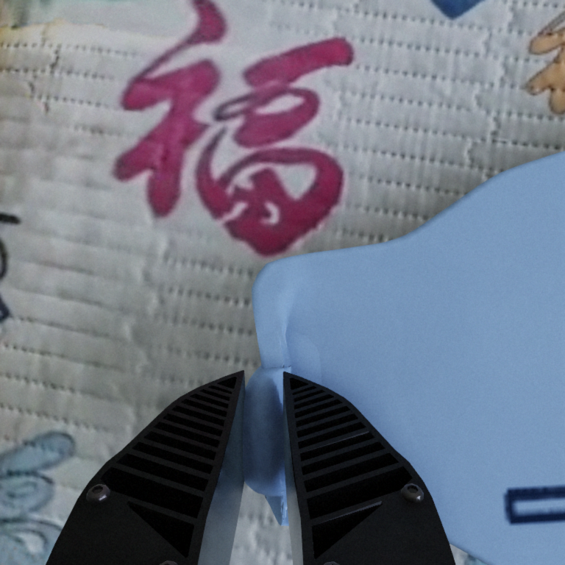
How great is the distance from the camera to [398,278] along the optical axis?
0.137 meters

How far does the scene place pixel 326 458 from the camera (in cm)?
9.3

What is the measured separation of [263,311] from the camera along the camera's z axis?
0.430 ft

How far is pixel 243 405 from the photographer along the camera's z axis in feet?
0.398

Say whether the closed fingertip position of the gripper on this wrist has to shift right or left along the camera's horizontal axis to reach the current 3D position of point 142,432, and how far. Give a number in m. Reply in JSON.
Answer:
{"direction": "left", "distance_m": 0.024}

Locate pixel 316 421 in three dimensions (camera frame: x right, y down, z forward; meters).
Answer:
(0.007, 0.030, 0.104)

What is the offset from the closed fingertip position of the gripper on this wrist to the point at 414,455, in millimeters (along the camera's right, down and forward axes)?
(41, 13, 8)

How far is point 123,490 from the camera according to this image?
0.301 feet

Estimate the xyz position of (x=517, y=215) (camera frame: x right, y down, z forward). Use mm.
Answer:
(69, -19, 142)

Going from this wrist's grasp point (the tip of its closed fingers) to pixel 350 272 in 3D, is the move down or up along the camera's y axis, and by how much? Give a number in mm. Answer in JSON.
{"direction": "up", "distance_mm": 38}

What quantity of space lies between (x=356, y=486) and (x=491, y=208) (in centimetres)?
9.2

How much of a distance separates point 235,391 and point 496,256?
84mm

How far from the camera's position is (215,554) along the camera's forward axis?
88mm

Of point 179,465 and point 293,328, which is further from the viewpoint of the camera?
point 293,328

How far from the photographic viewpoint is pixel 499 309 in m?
0.139

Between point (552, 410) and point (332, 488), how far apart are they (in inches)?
3.40

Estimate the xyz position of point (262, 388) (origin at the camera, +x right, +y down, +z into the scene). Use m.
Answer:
(-0.005, 0.027, 0.123)

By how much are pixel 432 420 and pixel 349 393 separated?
24 mm

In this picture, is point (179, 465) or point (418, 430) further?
point (418, 430)

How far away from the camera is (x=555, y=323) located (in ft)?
0.461

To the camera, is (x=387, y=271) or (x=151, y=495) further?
(x=387, y=271)

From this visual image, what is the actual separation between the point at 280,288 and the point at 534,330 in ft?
0.245

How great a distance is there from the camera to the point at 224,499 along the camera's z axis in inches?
3.70

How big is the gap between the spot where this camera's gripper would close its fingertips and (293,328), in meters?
0.025

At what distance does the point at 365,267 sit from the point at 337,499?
6.7cm
